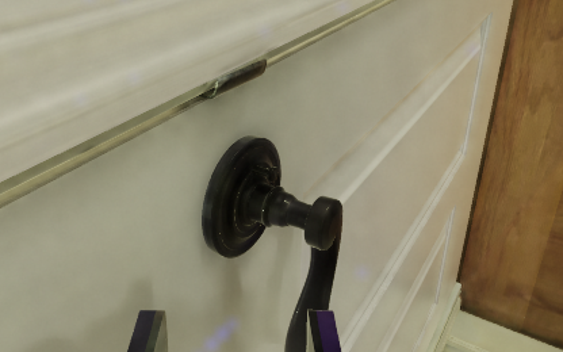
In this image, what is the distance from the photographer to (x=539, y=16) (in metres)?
0.982

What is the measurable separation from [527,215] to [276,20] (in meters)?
1.082

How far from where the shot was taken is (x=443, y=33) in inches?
22.42

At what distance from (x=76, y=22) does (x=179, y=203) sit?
10.9cm

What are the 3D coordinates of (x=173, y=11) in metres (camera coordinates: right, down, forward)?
(-0.036, -0.055, 0.170)

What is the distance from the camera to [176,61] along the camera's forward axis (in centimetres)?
18.2

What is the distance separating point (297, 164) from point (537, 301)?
1117 millimetres

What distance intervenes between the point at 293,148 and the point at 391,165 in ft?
0.759

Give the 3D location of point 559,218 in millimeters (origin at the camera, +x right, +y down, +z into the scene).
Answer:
(574, 85, 1135)

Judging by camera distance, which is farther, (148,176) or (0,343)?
(148,176)

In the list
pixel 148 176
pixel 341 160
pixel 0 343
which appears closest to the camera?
pixel 0 343

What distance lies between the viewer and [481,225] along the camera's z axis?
1233 mm

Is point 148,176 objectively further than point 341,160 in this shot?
No

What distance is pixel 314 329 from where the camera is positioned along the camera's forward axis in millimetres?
147

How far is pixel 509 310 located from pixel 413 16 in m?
1.038

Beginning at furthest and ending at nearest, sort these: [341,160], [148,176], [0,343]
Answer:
[341,160], [148,176], [0,343]

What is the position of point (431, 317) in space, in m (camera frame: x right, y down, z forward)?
(0.294, 0.278, 1.084)

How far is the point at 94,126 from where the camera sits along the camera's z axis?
0.163 metres

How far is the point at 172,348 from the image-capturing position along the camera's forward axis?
258mm

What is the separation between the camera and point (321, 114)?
13.40 inches

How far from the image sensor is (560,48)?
38.91 inches

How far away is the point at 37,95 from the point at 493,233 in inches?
48.21
